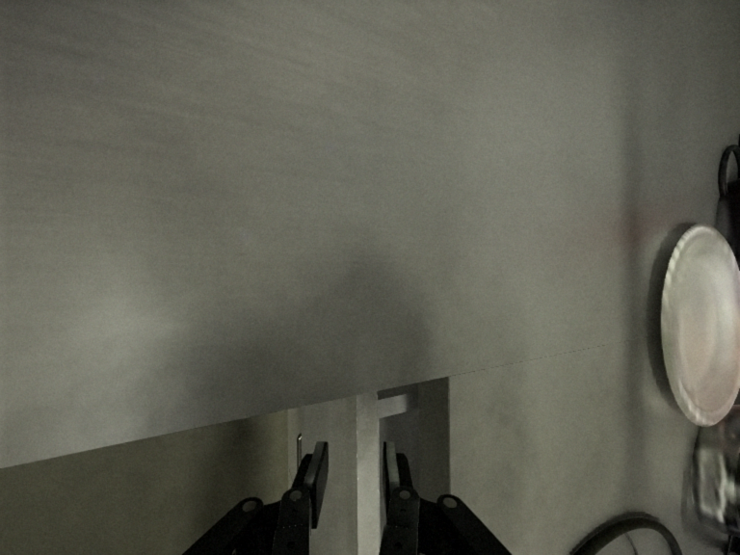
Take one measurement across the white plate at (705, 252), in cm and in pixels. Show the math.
Real size ≈ 22.7 cm
Edge pixels: (700, 223), (700, 425)
Size in pixels = 425 − 223 = 202 px
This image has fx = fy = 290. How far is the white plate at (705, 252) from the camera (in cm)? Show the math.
Distance from the camera = focal length × real size ÷ size in pixels = 290 × 22.7 ÷ 202 = 32.6 cm
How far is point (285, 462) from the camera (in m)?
1.029
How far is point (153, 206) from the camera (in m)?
0.122
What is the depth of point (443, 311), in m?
0.189
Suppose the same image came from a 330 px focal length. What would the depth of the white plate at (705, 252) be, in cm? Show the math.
Distance from the camera = focal length × real size ÷ size in pixels = 330 × 22.7 ÷ 202 = 37.1 cm
